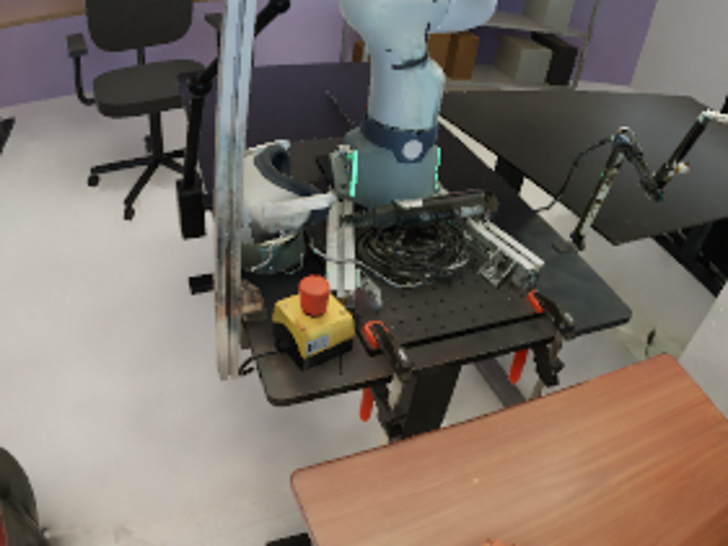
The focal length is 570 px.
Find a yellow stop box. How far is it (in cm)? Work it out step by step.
Pixel: (312, 340)
Edges: (277, 349), (341, 305)
Size in pixels = √((341 − 277)² + (349 − 305)²) = 78 px
Actual size ≈ 9.6 cm
Depth = focal length × actual size ÷ size in pixels = 570 × 9.6 ÷ 78 = 70.2 cm
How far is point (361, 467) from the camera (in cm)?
59.7
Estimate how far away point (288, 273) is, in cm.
83.3
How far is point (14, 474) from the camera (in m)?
1.113
